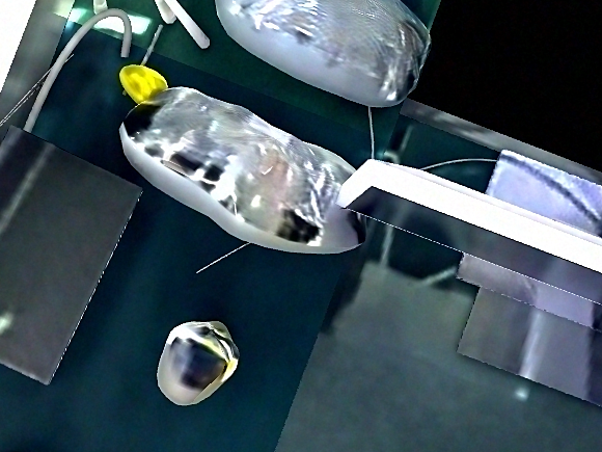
From the viewpoint of this photo, point (69, 12) is 2.53 m away.
The distance between the lens and point (516, 416) is 2.53 m.
The actual distance between the dark grey rectangular slab seen at (19, 309) and point (408, 138) is close to 0.52 m.
